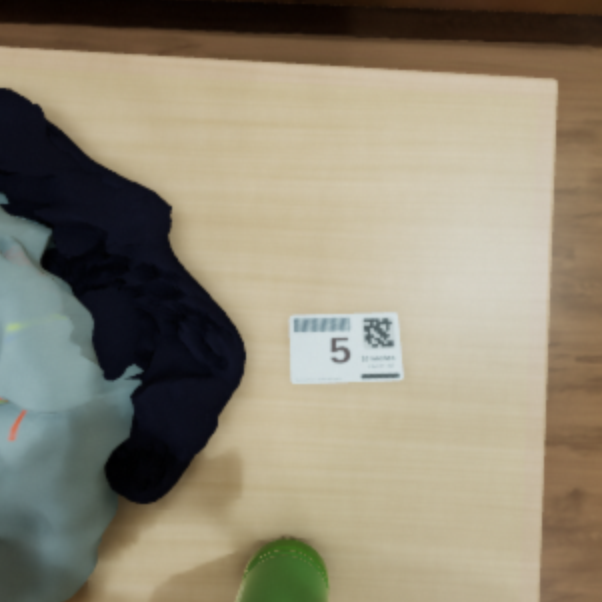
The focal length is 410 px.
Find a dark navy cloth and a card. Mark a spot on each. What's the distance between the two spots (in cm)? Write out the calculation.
Dark navy cloth: pixel (137, 225), depth ≈ 29.3 cm
Card: pixel (353, 361), depth ≈ 31.8 cm
Offset in the image plane ≈ 18.7 cm
Depth offset = 31.8 − 29.3 = 2.5 cm
Distance = √(offset in the image plane² + depth offset²) = √(18.7² + 2.5²) = 18.9 cm
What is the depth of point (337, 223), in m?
0.32
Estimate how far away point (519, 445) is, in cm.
32.1
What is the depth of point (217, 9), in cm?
77.4
